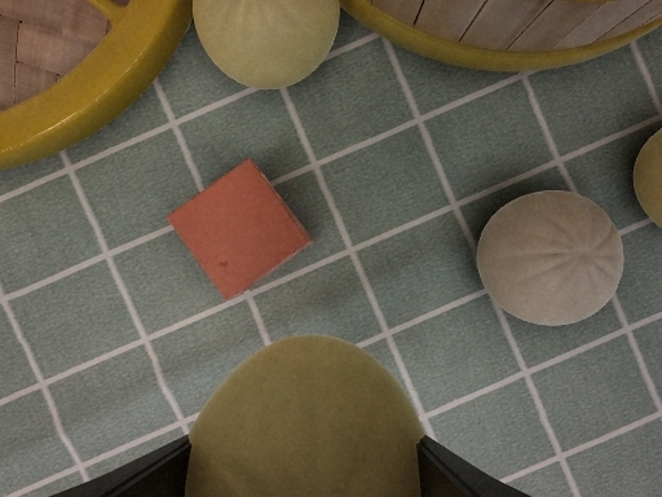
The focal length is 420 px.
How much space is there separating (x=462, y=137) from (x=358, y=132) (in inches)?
1.71

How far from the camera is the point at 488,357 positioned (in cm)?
17.8

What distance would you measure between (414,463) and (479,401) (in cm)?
11.1

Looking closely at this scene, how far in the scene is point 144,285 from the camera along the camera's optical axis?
17.5 cm

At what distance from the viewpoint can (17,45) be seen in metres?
0.150

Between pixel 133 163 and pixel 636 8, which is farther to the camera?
pixel 133 163

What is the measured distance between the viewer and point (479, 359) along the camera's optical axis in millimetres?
178

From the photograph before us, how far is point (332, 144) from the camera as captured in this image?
0.572 ft

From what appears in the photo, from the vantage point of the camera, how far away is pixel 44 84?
0.508 ft

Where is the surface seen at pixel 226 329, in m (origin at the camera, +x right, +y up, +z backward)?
(-0.044, -0.034, -0.176)

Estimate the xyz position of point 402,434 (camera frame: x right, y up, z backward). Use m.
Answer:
(0.014, -0.036, -0.081)

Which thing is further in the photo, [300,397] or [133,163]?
[133,163]

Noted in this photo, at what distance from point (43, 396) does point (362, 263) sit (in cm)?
14.6

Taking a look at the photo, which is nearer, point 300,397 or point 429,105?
point 300,397

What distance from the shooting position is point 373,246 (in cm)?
17.6

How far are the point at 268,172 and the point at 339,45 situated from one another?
0.060m

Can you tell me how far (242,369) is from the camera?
0.088 metres
